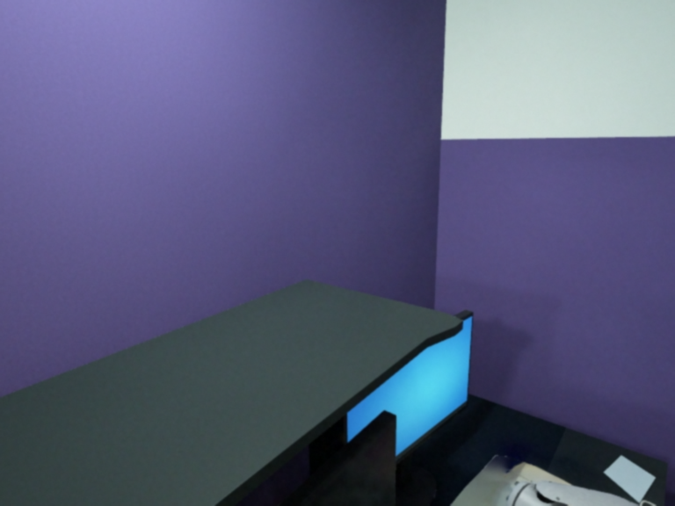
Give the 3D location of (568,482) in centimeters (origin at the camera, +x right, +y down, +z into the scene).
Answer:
(62.4, 62.2, 119.1)

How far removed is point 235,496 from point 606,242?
132.7cm

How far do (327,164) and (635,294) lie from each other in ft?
3.317

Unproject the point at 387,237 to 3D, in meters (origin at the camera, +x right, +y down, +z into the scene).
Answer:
(0.158, -0.049, 1.404)

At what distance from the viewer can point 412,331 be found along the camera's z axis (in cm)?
76.5

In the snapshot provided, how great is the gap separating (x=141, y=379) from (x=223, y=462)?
0.234 meters

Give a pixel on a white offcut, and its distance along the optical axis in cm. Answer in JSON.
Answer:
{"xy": [636, 484], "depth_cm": 117.7}

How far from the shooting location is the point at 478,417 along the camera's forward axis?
4.824ft

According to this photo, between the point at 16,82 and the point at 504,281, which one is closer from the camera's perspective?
the point at 16,82

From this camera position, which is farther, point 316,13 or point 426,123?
point 426,123

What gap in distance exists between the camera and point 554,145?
1.377 meters

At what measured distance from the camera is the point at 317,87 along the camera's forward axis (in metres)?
1.052

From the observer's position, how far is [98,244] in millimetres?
706

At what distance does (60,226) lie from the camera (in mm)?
658

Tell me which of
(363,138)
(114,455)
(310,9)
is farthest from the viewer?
(363,138)

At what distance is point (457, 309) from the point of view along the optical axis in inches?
67.27

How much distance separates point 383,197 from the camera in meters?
1.353

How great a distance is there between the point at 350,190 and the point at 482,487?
2.829ft
